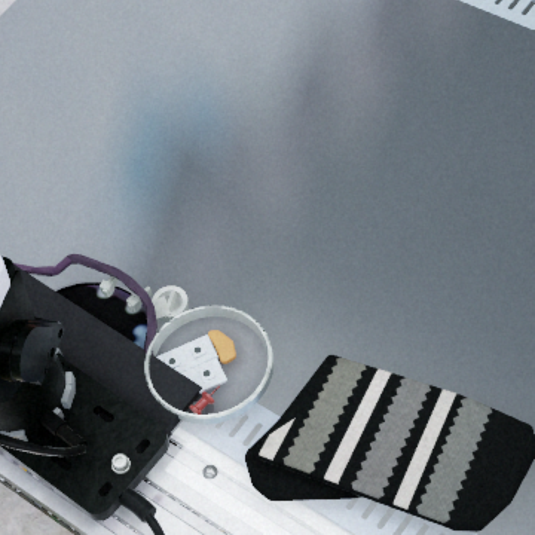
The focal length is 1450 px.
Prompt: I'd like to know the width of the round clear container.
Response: 8.2 cm.

